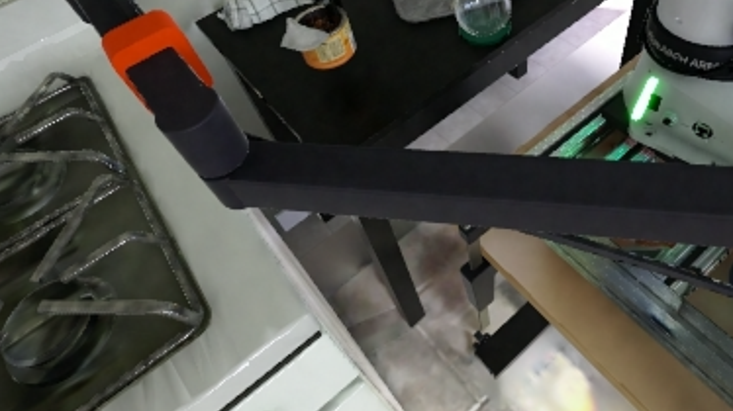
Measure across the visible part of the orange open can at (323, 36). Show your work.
Physical size ≈ 9.8 cm
Edges: (289, 48), (350, 28)
Size in pixels = √((350 − 289)² + (48 − 28)²) = 64 px
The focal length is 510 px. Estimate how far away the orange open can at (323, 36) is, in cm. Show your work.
Distance = focal length × physical size / size in pixels = 510 × 9.8 / 64 = 78.1 cm
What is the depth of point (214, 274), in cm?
45.2
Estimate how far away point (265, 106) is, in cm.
115.7
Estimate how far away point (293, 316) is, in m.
0.418
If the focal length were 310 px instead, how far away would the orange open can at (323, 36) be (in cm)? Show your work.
Distance = focal length × physical size / size in pixels = 310 × 9.8 / 64 = 47.5 cm
